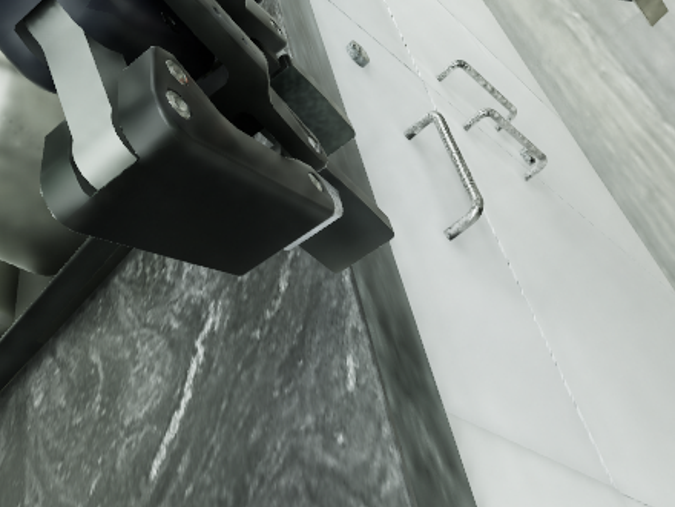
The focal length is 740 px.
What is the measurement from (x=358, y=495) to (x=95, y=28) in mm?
182

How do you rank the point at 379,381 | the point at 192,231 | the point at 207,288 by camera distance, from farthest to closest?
1. the point at 207,288
2. the point at 379,381
3. the point at 192,231

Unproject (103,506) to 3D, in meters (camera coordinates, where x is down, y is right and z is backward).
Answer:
(0.125, -0.116, -0.362)

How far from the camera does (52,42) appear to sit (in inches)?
4.96

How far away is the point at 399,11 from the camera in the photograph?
795 millimetres

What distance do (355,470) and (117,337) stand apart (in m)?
0.217

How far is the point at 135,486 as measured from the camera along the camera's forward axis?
0.349 metres

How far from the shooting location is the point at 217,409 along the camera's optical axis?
32.8 cm

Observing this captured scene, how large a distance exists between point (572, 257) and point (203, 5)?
589 mm

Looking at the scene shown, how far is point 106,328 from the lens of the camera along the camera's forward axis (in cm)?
44.0

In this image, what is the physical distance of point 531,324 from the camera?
1.548 feet

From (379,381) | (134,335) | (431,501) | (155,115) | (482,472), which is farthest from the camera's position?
(134,335)

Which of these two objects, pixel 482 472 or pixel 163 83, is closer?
pixel 163 83

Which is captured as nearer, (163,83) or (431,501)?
(163,83)

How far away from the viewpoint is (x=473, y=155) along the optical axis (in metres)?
0.636

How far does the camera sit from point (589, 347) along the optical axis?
0.539m

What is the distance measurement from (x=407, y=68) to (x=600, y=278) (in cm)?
27.2

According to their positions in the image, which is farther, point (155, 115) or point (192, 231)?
point (192, 231)

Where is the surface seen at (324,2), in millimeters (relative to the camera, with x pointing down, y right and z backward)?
(-199, -10, -583)

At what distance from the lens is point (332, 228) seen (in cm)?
19.8

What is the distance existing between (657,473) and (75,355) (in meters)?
0.373

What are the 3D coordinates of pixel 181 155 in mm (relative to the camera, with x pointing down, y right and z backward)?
(-15, -24, -115)

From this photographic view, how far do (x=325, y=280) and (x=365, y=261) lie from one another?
22 mm
